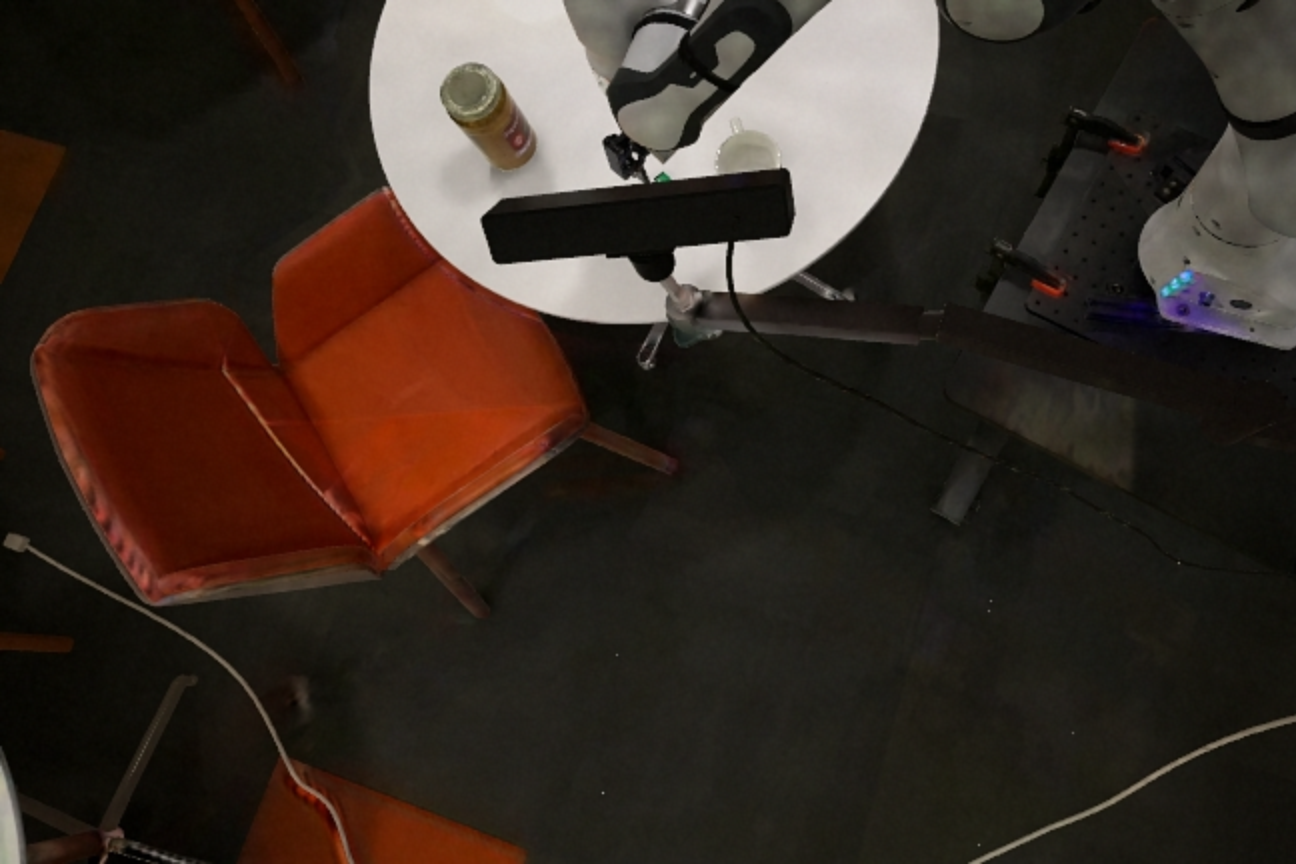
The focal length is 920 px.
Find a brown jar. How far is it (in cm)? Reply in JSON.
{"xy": [503, 147], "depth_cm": 135.7}
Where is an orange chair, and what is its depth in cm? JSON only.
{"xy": [201, 475], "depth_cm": 143.4}
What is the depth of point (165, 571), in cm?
129.1
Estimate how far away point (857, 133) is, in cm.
137.3
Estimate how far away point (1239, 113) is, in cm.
73.8
